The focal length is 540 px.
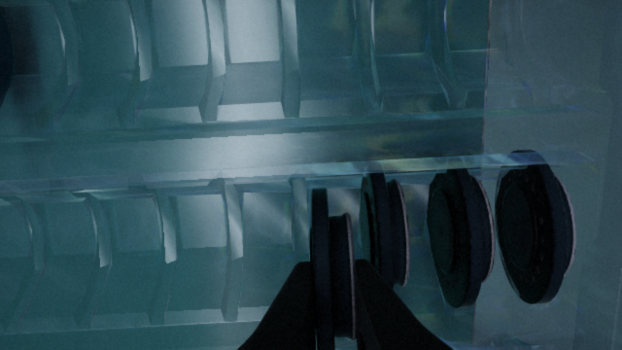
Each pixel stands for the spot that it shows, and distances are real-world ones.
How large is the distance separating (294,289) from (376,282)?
0.01 meters

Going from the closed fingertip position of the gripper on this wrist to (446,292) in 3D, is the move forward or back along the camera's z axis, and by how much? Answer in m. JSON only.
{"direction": "forward", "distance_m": 0.027}

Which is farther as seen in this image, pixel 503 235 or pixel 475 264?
pixel 503 235

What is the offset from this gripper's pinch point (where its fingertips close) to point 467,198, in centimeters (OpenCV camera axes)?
(3.1, -1.8, 0.7)

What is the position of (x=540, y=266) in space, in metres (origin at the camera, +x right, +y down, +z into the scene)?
(0.055, 0.022, 0.129)

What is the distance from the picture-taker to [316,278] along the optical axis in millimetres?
102

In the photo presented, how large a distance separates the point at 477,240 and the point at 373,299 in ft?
0.14

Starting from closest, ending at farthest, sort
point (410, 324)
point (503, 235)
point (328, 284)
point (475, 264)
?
point (410, 324) < point (328, 284) < point (475, 264) < point (503, 235)

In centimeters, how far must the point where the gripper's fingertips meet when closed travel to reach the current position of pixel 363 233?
3.1

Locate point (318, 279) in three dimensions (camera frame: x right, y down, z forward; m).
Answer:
(0.001, 0.020, 0.102)

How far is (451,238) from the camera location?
0.436 feet

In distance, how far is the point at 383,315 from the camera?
84mm

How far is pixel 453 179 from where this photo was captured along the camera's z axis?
13.0cm

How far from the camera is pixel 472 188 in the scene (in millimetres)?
125

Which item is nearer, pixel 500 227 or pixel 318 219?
pixel 318 219

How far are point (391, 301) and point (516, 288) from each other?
7.2 centimetres

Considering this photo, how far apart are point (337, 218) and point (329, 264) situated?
0.059 feet

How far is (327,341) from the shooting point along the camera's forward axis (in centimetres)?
10.4

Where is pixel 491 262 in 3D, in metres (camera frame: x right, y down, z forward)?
(0.043, 0.021, 0.130)

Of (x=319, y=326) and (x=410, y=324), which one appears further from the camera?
(x=319, y=326)

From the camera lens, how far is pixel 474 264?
0.403 ft

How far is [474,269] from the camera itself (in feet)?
0.40

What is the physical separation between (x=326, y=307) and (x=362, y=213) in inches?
1.91

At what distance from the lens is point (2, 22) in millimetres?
137

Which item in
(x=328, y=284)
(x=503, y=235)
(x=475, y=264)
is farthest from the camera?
(x=503, y=235)

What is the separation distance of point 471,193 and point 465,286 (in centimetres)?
2.2
